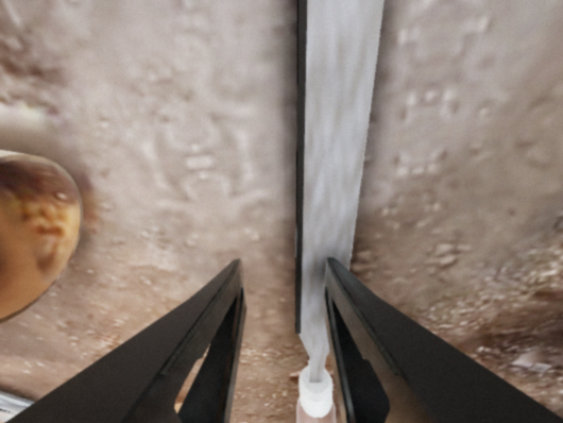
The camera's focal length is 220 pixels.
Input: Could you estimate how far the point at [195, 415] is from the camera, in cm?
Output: 7.0 centimetres.
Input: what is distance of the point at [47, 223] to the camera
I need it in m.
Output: 0.094 metres.
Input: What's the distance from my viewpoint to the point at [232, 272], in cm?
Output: 8.6 centimetres.
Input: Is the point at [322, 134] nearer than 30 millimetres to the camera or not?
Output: Nope.
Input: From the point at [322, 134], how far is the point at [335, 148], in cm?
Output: 0.7 centimetres.
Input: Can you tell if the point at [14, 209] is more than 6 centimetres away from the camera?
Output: Yep.
